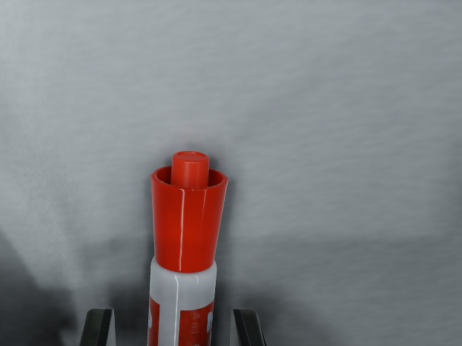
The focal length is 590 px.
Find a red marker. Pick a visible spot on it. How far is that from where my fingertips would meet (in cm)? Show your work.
Where the fingertips would meet: at (172, 337), depth ~ 16.4 cm
Red marker: at (174, 327), depth ~ 15.3 cm
Ahead = object depth - fingertip depth = 15.3 - 16.4 = -1.1 cm
Right of the fingertips ~ 0.1 cm
Down from the fingertips ~ -0.5 cm
Distance = sqrt(ahead**2 + right**2 + down**2) = sqrt((-1.1)**2 + 0.1**2 + (-0.5)**2) = 1.2 cm
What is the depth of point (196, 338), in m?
0.15
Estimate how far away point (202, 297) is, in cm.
15.1
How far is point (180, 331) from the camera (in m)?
0.15
